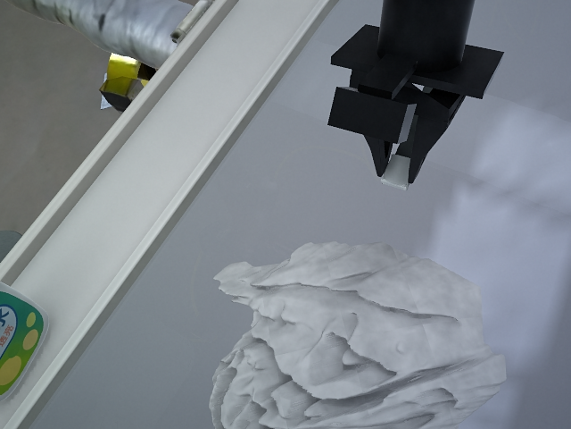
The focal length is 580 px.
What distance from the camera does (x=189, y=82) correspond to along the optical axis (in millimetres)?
617

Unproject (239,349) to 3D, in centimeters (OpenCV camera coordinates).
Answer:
(-3.5, 10.3, 44.4)

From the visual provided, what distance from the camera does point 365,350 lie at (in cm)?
41.9

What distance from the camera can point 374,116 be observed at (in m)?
0.32

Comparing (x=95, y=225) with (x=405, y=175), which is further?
(x=95, y=225)

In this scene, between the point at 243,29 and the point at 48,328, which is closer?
the point at 48,328

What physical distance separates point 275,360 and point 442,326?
128 mm

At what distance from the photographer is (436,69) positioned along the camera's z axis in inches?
14.68

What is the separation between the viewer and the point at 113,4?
0.72 meters

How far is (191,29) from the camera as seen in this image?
24.90 inches

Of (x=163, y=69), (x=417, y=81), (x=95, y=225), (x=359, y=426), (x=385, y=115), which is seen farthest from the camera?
(x=163, y=69)

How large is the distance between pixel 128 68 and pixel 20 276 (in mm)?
409

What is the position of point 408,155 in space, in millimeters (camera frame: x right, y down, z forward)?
(99, -48, 470)

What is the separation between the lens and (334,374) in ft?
1.39

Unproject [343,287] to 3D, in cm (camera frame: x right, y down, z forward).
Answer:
(4.5, 5.7, 45.5)

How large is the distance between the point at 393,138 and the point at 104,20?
52.4cm

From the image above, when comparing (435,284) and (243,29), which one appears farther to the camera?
(243,29)

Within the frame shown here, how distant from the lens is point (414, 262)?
479 mm

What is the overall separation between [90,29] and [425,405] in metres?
0.59

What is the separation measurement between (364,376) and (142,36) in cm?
48.6

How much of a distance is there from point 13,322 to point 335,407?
0.858ft

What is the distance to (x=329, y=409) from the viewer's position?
408 mm

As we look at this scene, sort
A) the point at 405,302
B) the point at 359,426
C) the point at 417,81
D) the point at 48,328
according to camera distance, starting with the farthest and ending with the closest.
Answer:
the point at 48,328
the point at 405,302
the point at 359,426
the point at 417,81
